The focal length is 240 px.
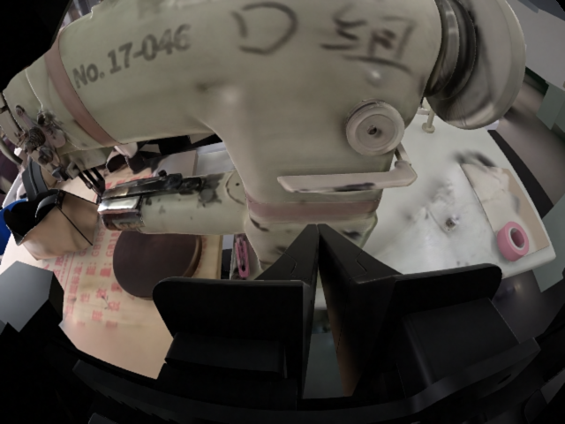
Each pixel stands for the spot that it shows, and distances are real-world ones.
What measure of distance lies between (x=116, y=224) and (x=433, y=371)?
0.391 metres

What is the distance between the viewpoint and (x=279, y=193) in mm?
222

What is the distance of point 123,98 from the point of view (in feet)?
0.452

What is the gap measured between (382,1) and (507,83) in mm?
94

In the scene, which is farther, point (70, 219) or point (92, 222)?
point (92, 222)

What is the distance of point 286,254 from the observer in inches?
2.95

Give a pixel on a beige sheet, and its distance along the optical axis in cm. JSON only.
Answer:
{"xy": [506, 190], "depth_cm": 44.2}

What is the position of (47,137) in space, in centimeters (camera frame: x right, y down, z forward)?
(-23.8, -7.6, 14.9)

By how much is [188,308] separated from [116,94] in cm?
17.7

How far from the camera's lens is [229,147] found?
0.184 m

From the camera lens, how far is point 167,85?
0.447 ft

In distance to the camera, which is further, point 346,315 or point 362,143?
point 362,143

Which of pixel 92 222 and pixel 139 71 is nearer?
pixel 139 71

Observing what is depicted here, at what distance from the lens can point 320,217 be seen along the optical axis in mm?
248

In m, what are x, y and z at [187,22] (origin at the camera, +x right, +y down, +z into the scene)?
(-0.055, -0.110, 0.100)

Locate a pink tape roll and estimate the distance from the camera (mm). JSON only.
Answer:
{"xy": [512, 233], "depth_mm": 360}

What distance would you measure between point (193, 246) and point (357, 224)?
271 mm

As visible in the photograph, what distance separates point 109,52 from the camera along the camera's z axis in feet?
0.345

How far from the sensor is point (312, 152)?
180mm
